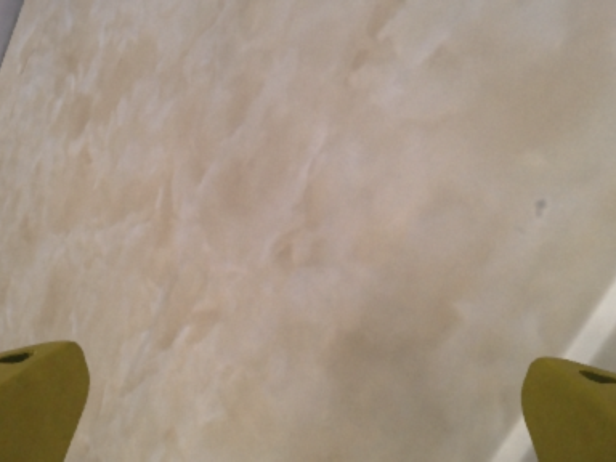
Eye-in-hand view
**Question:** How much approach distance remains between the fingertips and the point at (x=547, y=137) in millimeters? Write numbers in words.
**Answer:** eighty-six millimetres

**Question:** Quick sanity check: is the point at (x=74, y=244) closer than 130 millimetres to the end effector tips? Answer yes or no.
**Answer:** no

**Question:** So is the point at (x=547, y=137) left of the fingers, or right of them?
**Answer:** right

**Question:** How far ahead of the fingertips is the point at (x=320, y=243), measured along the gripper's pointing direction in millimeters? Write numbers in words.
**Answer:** one hundred ten millimetres

